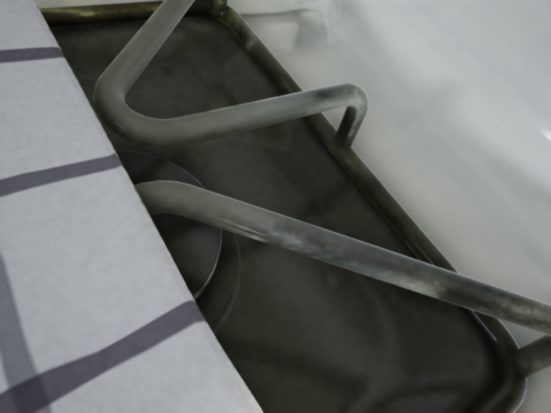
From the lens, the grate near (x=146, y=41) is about 11.9 centimeters away.
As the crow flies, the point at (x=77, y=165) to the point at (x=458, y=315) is 12.7 centimeters.
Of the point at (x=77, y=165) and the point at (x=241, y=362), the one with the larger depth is the point at (x=241, y=362).
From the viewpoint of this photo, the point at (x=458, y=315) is 13.6 centimeters away.
